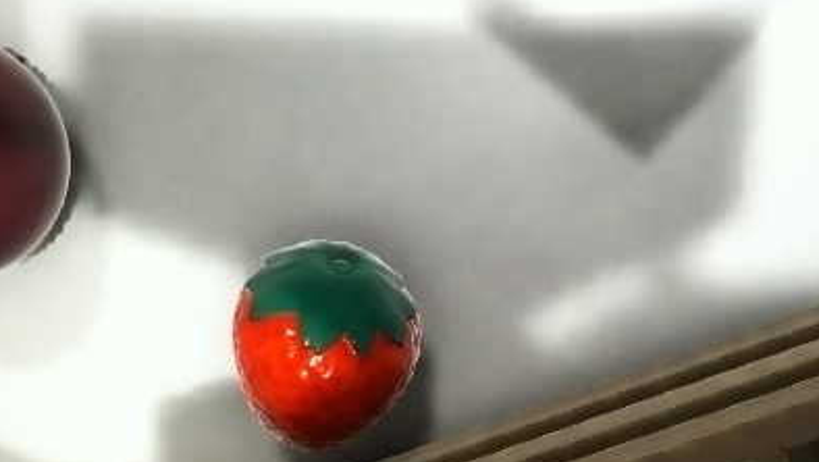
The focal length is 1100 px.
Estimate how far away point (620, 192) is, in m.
0.260
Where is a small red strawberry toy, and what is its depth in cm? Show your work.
Pixel: (314, 344)
Endpoints: (295, 245), (358, 436)
Span in pixels = √((358 − 295)² + (436 − 245)²) = 201 px
True span ≈ 4.5 cm
Depth = focal length × true span ÷ span in pixels = 1100 × 4.5 ÷ 201 = 24.6 cm
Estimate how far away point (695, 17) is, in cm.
24.8
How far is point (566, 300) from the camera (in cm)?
26.8
